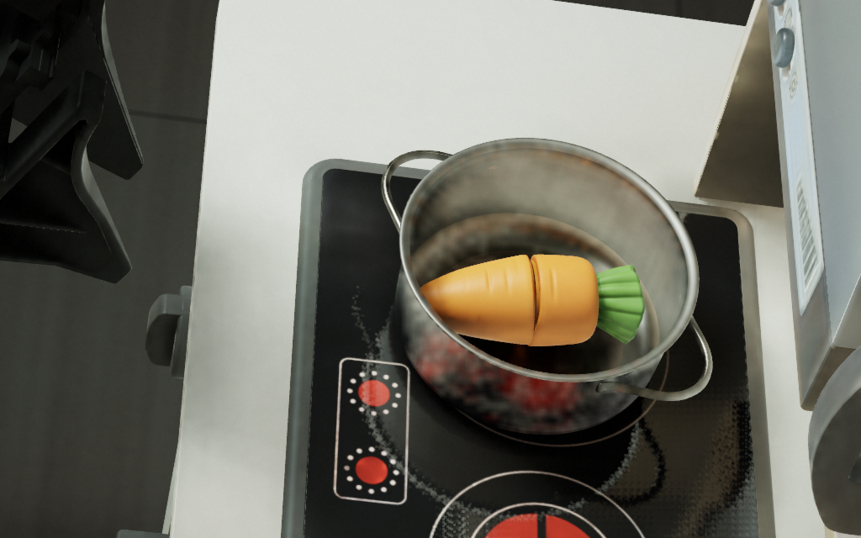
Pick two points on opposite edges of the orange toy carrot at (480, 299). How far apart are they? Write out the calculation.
Actual size ≈ 3.0 cm
Edges: (473, 265), (489, 339)
Apparent size = √((489 − 473)² + (339 − 265)²) = 76 px
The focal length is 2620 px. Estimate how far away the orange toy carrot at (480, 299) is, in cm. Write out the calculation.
Depth = focal length × actual size ÷ apparent size = 2620 × 3.0 ÷ 76 = 103.4 cm
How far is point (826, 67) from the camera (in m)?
0.799
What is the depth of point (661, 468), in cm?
105.1
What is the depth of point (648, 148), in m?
1.159
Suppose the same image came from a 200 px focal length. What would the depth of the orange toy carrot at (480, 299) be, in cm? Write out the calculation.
Depth = focal length × actual size ÷ apparent size = 200 × 3.0 ÷ 76 = 7.9 cm
